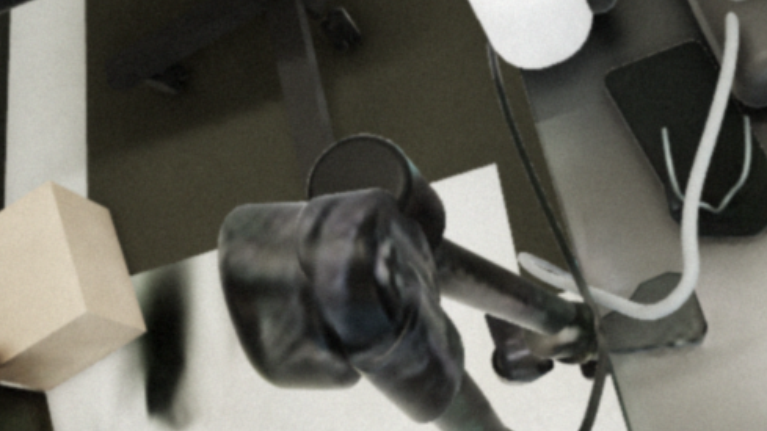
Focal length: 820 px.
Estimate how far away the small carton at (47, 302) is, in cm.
125.7
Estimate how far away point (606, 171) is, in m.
0.38
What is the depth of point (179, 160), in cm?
136.4
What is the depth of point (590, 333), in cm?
31.4
